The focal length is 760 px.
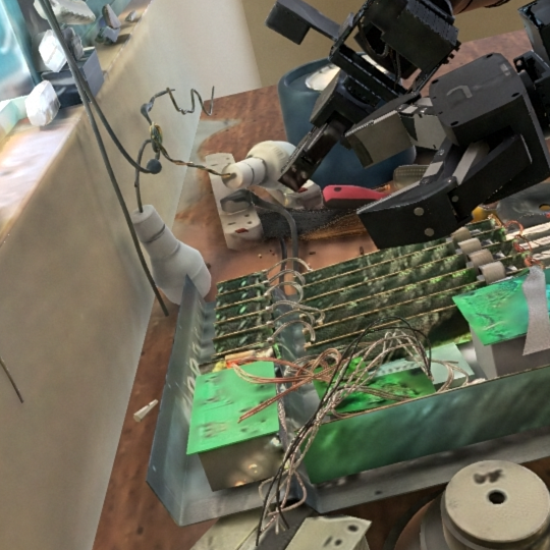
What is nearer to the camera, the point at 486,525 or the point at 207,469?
the point at 486,525

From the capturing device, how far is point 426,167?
0.992m

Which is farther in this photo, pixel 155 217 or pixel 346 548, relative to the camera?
pixel 155 217

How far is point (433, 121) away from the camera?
476 mm

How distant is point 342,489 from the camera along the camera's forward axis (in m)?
0.522

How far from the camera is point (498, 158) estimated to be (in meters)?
0.404

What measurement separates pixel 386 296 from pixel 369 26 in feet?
1.028

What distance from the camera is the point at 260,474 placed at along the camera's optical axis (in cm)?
52.4

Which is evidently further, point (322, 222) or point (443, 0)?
point (322, 222)

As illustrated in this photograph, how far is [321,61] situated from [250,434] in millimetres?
726

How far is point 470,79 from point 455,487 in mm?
252

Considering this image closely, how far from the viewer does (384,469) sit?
0.530 metres

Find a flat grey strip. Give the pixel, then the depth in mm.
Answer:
(537, 289), 555 mm

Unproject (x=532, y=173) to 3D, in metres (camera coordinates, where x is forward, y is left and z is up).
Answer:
(0.427, -0.143, 0.056)

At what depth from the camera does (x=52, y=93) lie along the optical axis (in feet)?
2.512

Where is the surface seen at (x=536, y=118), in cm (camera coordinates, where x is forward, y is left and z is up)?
(41.8, -14.2, 8.5)

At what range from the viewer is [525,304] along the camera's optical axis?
567 millimetres

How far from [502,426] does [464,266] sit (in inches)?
9.45

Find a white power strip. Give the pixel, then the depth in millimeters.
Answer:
[231,204], 999 millimeters
